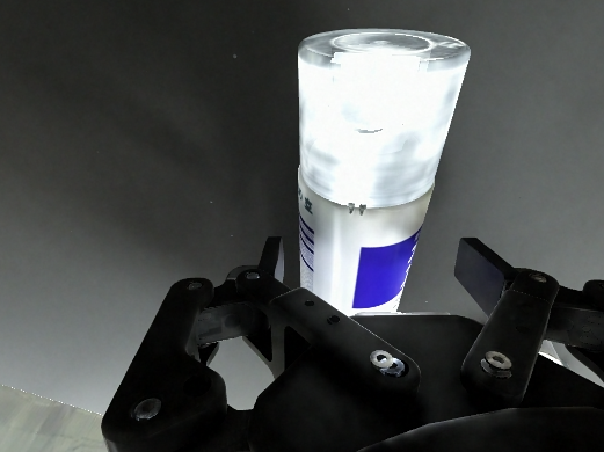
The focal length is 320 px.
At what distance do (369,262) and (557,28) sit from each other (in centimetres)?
12.5

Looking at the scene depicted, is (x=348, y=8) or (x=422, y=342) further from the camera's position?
(x=348, y=8)

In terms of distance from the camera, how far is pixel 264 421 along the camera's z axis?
65mm

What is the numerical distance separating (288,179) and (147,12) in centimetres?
9.8

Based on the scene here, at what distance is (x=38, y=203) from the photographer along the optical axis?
200mm

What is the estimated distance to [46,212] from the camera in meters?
0.205

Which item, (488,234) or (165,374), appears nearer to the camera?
(165,374)

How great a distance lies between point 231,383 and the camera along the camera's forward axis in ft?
1.172

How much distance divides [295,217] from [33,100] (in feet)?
0.481

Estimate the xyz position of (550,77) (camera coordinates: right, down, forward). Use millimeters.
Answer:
(113, -68, 146)

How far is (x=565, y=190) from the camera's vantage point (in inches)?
7.29

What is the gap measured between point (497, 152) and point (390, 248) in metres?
0.090

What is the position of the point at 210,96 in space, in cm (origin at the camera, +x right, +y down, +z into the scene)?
(-4.4, -6.2, 15.6)

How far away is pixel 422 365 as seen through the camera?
77 millimetres

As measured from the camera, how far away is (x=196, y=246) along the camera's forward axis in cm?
22.1

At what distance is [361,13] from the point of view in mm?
133

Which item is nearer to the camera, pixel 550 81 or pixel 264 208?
pixel 550 81
